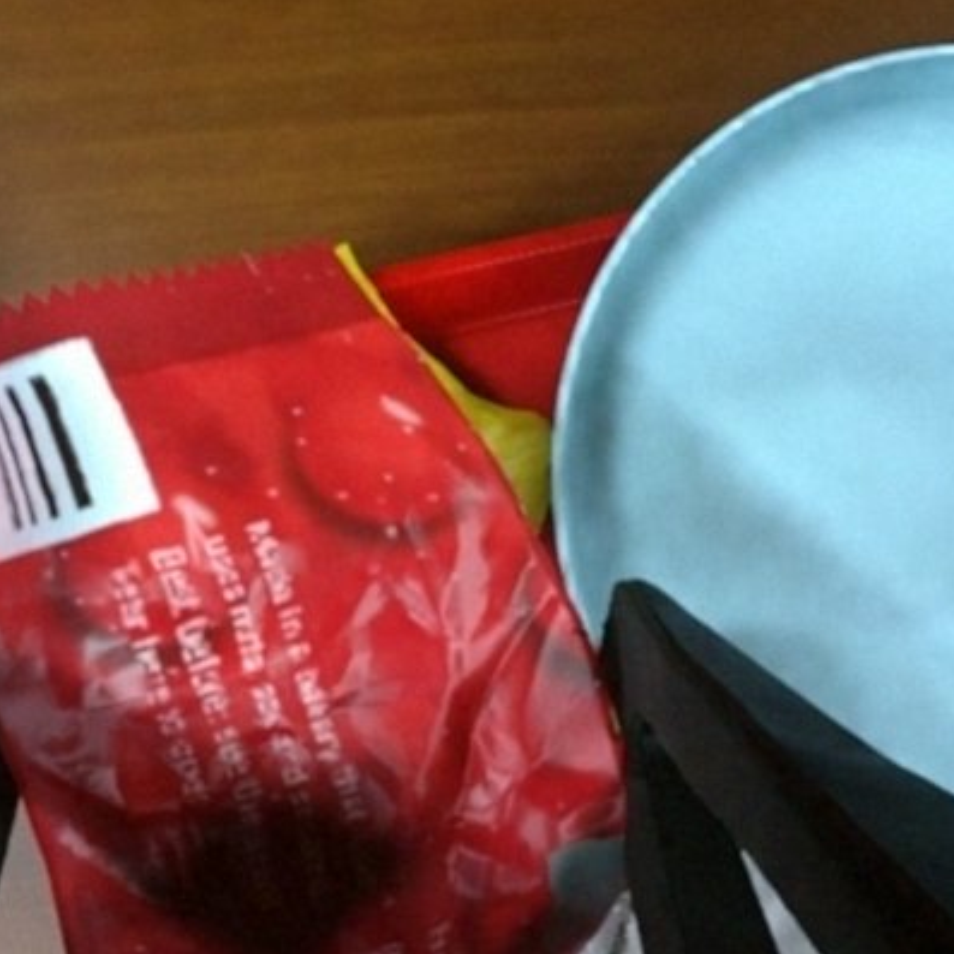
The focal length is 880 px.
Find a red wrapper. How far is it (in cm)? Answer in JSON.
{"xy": [313, 553], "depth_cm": 8.3}
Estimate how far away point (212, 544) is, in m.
0.08
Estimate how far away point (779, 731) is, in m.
0.06
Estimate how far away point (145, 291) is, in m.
0.09
